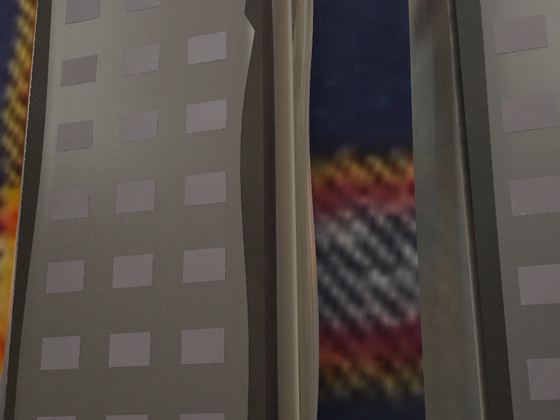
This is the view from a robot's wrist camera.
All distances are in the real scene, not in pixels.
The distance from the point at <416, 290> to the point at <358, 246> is 1.3 cm.
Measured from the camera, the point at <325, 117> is 14.1 cm away.
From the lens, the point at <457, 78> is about 10.9 cm away.
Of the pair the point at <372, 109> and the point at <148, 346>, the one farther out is the point at <372, 109>.
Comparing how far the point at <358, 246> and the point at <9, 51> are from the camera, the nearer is the point at <358, 246>.
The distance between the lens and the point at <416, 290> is 12.7 cm.
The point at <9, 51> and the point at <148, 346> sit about 8.8 cm from each other.
